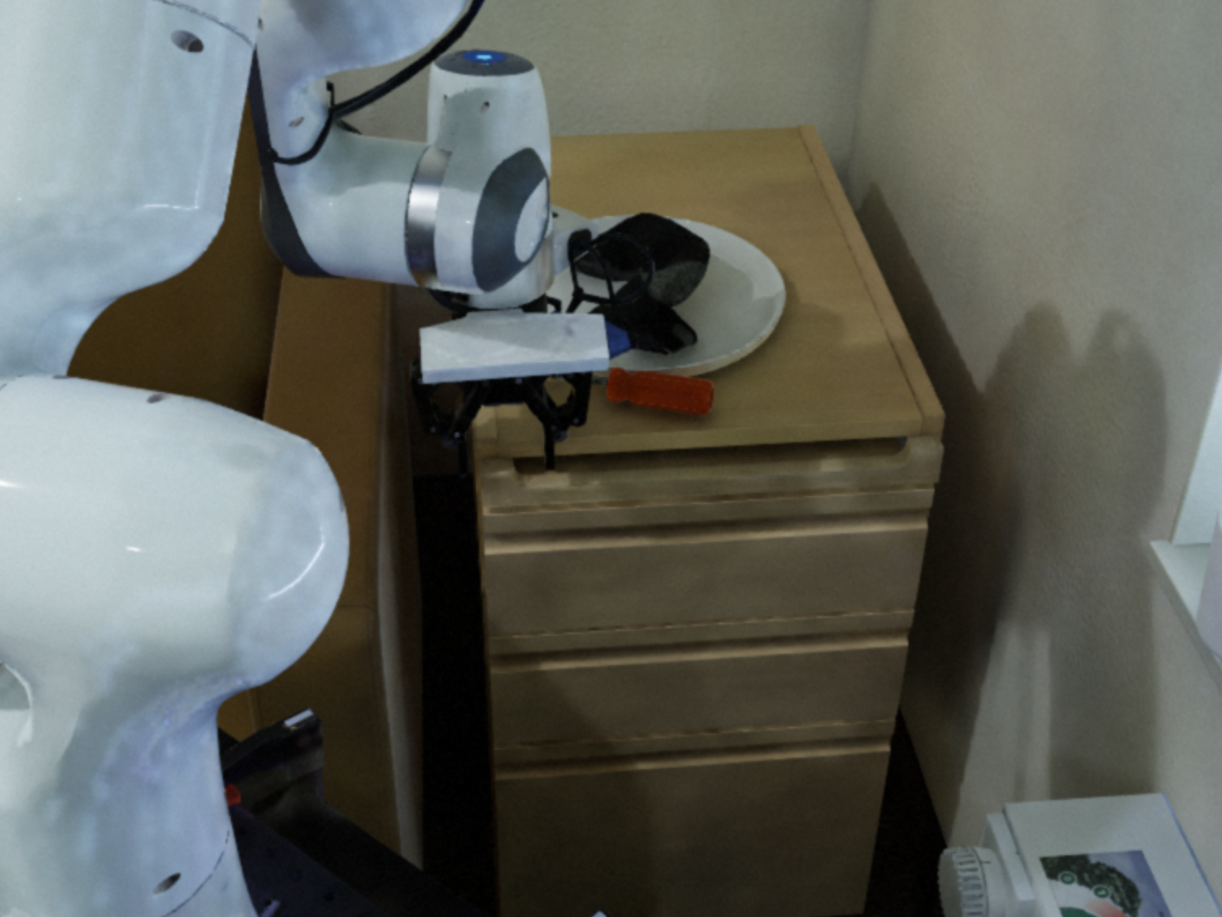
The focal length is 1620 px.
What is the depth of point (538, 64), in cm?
192.4
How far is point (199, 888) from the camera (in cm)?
71.3
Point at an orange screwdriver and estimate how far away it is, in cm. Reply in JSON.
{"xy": [641, 392], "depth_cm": 135.0}
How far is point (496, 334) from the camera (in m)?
1.144
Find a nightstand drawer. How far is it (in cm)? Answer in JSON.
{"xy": [610, 823], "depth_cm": 159.2}
